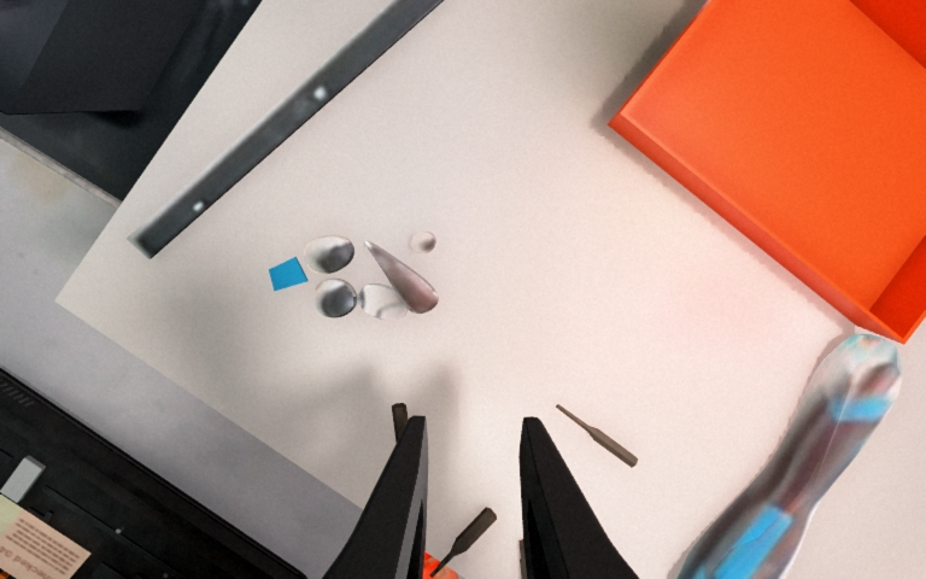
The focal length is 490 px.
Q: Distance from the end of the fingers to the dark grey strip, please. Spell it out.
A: one hundred seven millimetres
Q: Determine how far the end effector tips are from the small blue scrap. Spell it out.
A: seventy-five millimetres
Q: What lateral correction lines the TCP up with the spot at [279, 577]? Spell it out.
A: eighty-seven millimetres to the left
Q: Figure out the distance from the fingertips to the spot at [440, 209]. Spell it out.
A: sixty-eight millimetres
